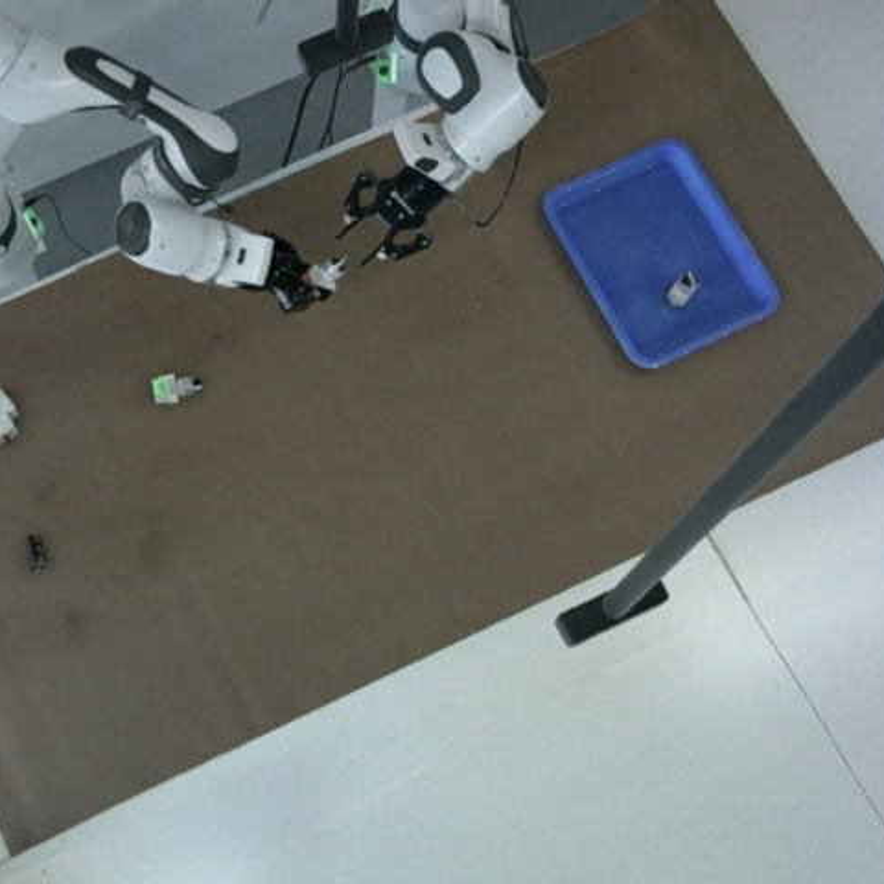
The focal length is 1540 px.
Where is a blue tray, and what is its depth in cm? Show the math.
Pixel: (676, 232)
Opposite edges: (610, 164), (714, 341)
Apparent size = sqrt((714 - 610)^2 + (341 - 164)^2) = 205 px
True size: about 33.3 cm
Depth = focal length * true size / apparent size = 1540 * 33.3 / 205 = 250.2 cm
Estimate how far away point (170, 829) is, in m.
2.21
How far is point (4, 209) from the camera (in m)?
2.41
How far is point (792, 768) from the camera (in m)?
2.21
